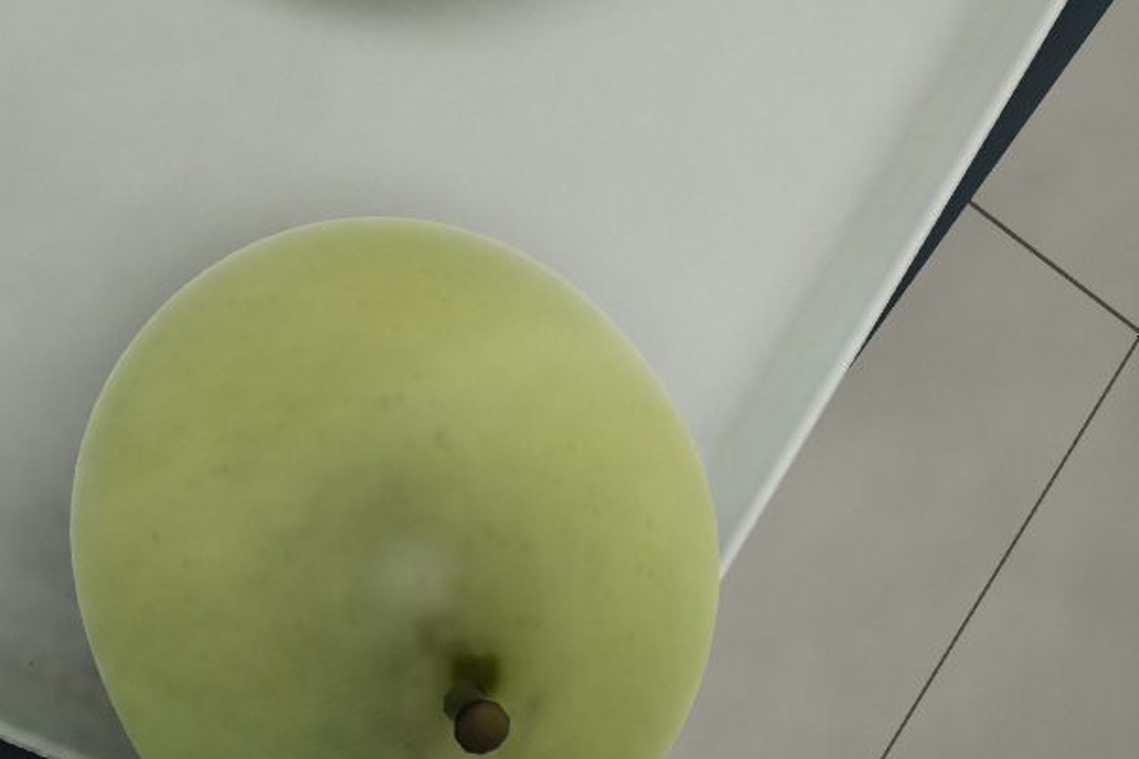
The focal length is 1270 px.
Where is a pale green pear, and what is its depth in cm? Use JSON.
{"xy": [334, 564], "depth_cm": 11.1}
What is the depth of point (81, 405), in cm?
17.4
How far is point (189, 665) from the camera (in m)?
0.12
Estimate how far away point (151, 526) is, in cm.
11.9
